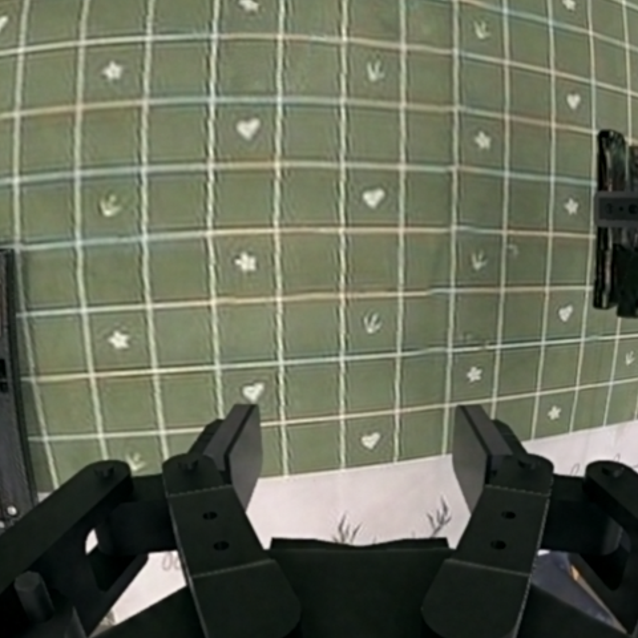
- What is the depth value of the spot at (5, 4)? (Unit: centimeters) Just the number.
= 29.5
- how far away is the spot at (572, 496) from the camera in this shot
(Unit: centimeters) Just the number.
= 9.7
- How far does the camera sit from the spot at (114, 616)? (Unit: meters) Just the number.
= 0.413
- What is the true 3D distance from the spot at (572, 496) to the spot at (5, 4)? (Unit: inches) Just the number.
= 17.8
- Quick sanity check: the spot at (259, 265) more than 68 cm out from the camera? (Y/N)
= N
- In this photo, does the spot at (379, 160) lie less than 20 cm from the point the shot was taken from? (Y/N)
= N
